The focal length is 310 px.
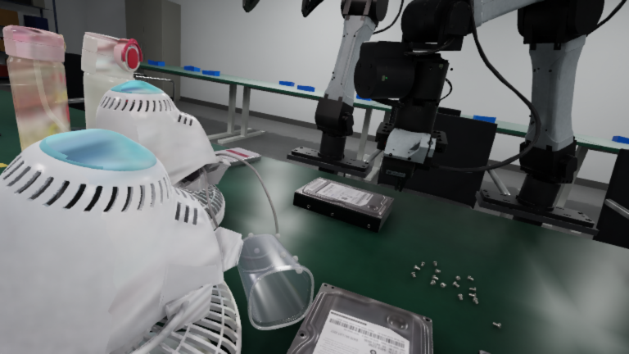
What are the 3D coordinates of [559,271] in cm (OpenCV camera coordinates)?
(34.2, 13.2, 43.1)

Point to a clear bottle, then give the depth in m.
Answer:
(49,112), 0.511 m

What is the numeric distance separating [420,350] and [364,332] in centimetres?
4.3

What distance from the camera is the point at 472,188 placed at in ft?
4.802

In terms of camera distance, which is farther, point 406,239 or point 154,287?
point 406,239

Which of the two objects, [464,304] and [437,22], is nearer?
[464,304]

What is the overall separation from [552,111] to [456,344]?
476 mm

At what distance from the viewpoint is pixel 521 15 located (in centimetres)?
51.8

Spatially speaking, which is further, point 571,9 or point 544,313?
point 571,9

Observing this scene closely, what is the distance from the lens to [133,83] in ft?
1.128

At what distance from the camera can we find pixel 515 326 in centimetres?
31.2

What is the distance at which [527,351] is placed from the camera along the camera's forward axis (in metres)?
0.283

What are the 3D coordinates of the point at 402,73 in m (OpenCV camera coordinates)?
(0.112, -0.131, 0.392)

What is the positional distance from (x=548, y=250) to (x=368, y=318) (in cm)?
40.0

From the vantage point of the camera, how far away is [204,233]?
7.95 inches

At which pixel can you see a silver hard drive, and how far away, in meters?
(325, 194), 0.507 meters

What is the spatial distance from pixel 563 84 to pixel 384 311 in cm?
51.9

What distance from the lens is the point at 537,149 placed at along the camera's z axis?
59.5 cm

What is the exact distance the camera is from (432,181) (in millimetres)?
1534

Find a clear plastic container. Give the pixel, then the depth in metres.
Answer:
(273, 283), 0.316 metres
